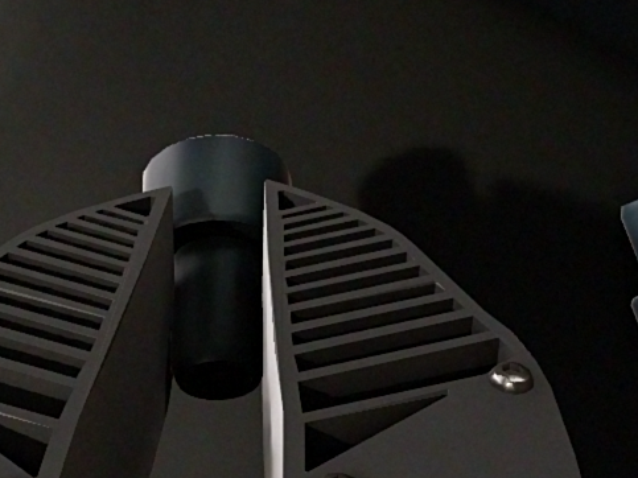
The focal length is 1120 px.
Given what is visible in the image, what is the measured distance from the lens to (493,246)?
226mm

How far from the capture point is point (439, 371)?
10.3cm

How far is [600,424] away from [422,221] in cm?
5.2

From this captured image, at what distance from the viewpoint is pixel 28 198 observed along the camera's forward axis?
23.3 cm

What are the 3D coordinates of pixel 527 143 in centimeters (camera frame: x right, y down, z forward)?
(4.3, -2.0, 22.7)

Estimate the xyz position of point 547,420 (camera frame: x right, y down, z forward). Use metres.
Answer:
(0.019, 0.015, 0.093)

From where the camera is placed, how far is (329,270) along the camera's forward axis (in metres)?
0.115

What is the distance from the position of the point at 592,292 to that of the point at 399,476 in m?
0.146

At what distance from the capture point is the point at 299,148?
0.230m

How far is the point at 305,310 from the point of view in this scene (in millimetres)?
108

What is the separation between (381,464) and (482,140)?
0.485 ft

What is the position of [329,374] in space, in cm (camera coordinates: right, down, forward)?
(0.1, 1.2, 9.8)

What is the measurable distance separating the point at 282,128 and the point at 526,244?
5.5cm

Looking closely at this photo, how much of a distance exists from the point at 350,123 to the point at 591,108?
49 millimetres

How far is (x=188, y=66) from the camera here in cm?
23.3

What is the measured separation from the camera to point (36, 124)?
9.20 inches

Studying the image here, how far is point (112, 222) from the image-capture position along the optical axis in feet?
0.410
